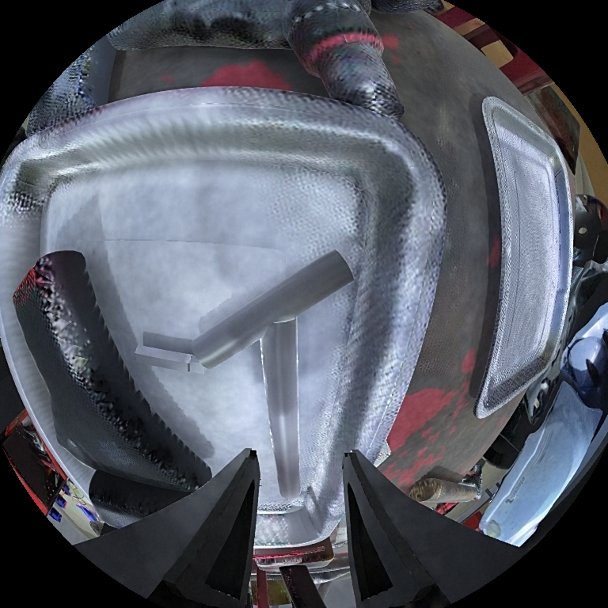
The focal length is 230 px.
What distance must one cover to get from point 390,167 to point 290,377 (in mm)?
106

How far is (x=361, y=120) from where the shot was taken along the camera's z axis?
0.062 m

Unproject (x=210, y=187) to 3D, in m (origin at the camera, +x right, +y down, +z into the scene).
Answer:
(-0.045, -0.056, 0.095)

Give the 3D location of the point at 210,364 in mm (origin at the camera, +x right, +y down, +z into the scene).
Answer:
(-45, 29, 101)

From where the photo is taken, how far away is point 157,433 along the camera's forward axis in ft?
0.333

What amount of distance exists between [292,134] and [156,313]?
0.351ft

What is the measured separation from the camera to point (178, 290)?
0.342 ft

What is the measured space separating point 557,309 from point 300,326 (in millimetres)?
327

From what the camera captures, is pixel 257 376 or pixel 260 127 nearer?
pixel 260 127

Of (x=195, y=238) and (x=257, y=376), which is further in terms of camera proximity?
(x=257, y=376)

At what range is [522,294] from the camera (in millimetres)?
149

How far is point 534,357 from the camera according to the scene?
182 mm

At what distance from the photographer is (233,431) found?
0.132 metres

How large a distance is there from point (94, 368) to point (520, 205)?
317 mm

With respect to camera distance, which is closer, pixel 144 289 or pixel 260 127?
pixel 260 127

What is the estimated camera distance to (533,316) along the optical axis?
162 millimetres

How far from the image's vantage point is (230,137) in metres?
0.073

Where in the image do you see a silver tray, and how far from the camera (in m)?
(536, 208), 0.129 m
